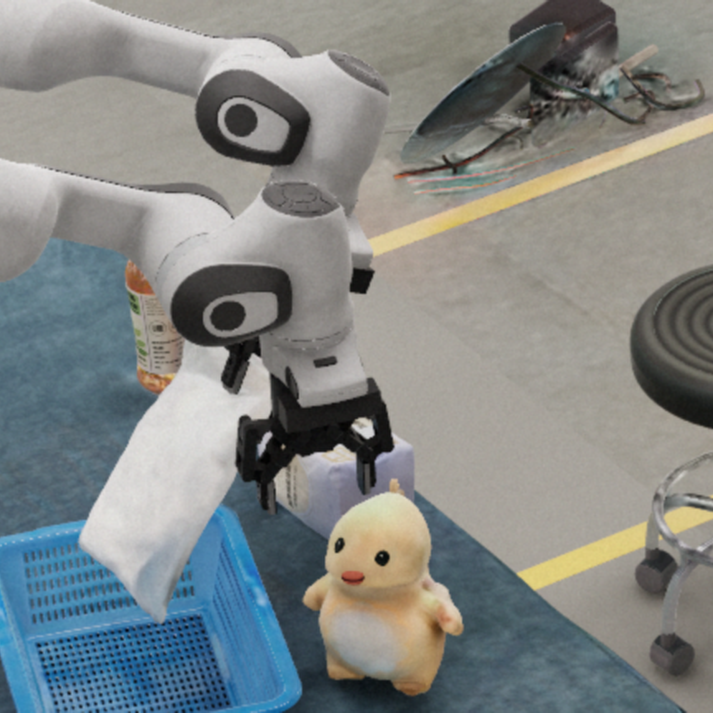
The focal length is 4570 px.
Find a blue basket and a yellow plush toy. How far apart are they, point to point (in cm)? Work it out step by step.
Blue basket: pixel (258, 642), depth: about 445.6 cm
Yellow plush toy: pixel (390, 641), depth: about 445.3 cm
Offset across the image: about 12.8 cm
Depth offset = 445.6 - 445.3 = 0.3 cm
Total distance = sqrt(offset across the image^2 + depth offset^2) = sqrt(12.8^2 + 0.3^2) = 12.8 cm
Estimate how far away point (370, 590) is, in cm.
445.3
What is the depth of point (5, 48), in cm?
436.2
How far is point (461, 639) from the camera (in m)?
4.575
